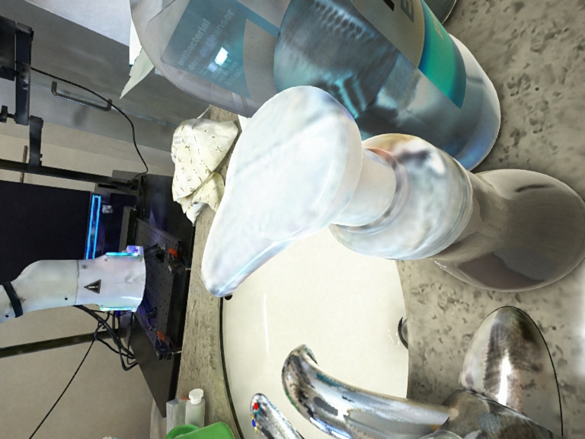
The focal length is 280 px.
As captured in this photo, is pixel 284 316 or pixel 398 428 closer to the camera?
pixel 398 428

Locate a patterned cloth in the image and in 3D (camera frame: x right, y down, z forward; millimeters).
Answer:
[212, 136], at (-130, -134, 461)

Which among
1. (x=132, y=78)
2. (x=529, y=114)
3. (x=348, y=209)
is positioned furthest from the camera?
(x=132, y=78)

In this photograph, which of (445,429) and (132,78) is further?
(132,78)

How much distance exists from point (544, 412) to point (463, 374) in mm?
40

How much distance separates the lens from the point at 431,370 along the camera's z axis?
0.695 ft

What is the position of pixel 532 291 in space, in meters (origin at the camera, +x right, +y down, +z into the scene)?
(0.146, 0.044, 0.173)

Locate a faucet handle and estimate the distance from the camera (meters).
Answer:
[260, 405], 0.168 meters

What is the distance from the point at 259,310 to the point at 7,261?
91.9cm

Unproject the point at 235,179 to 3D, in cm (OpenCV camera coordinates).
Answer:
(-1.4, -1.0, 6.9)

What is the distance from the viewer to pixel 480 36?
208mm

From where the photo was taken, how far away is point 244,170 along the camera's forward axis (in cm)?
6.7

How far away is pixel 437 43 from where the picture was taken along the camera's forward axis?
5.17 inches

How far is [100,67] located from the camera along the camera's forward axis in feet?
3.381

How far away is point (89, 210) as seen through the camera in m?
1.043

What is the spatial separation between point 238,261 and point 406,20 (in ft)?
0.376

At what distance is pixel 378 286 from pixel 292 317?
0.171 metres

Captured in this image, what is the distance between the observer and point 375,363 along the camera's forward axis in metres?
0.396

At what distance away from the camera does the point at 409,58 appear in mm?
118
